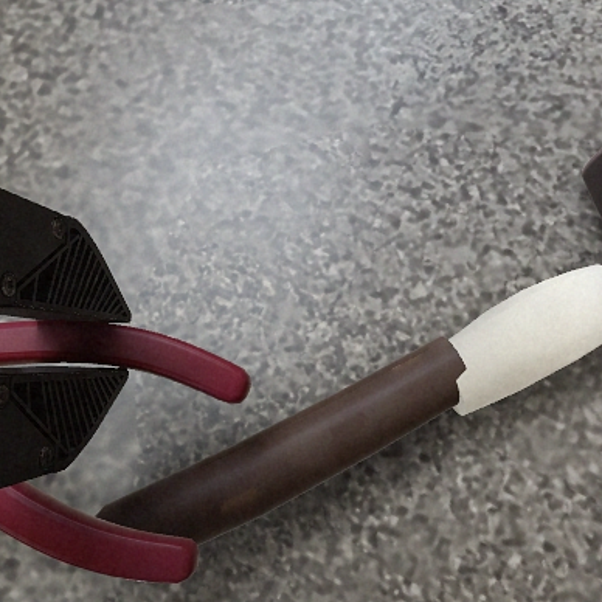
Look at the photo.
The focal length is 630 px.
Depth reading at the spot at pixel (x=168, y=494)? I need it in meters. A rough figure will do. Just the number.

0.20

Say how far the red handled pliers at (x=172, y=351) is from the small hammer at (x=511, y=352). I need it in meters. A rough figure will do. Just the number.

0.11

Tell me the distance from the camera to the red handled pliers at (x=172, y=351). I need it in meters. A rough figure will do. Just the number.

0.19

